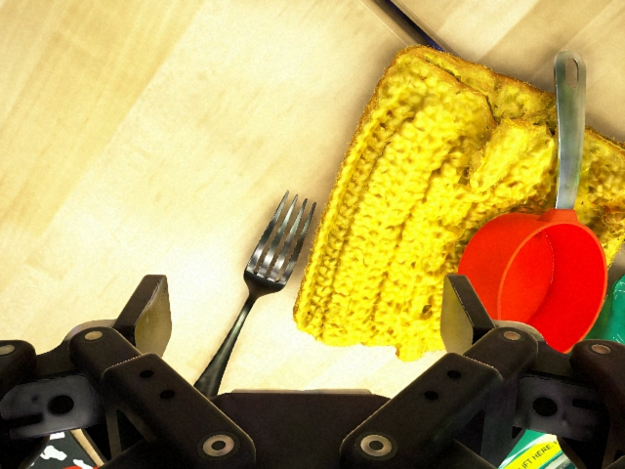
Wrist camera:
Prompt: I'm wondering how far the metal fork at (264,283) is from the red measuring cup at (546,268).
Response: 16.6 cm.

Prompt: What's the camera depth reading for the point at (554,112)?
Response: 28.4 cm.

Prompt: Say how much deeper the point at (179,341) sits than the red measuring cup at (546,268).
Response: 8.7 cm.

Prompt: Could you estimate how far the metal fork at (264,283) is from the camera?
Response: 34.9 cm.

